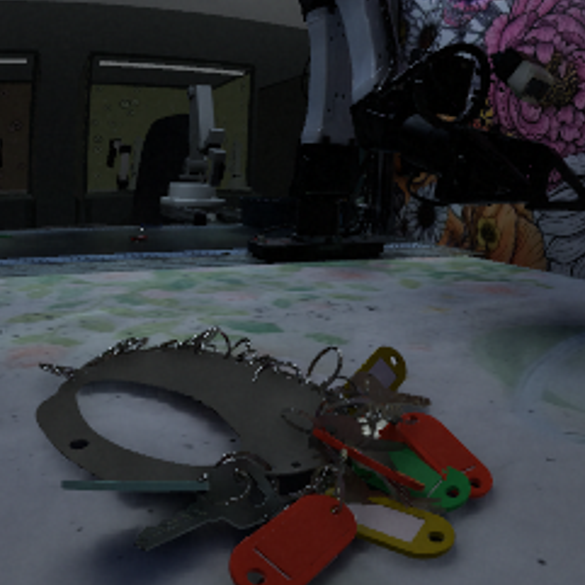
[request] How do the point at (309, 489) and the point at (61, 547) compare, which is closer to the camera?
[reply] the point at (61, 547)
[request] How far into the scene is the silver metal key holder near (302, 535), counting from the camera in mm?
[reply] 148 millimeters
[request] Tell me the distance between the silver metal key holder near (302, 535) and the point at (61, 547). Answer in mm.
[reply] 76 millimeters
